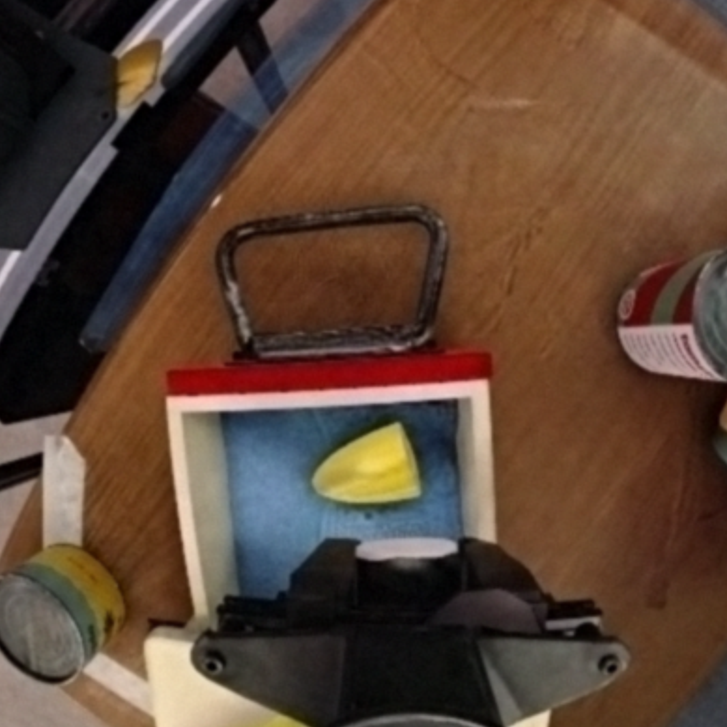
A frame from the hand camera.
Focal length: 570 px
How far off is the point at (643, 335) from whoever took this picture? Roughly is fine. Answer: Approx. 9 inches
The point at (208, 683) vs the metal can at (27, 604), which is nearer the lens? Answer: The point at (208, 683)
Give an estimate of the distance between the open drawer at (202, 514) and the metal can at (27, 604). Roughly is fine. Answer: Approx. 5 inches
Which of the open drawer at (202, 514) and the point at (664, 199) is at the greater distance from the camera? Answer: The point at (664, 199)
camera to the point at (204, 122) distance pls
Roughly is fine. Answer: Approx. 30 inches
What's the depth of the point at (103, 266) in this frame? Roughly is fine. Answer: Approx. 26 inches
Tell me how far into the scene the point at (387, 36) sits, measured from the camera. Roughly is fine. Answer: Approx. 11 inches
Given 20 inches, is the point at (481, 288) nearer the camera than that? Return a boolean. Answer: True
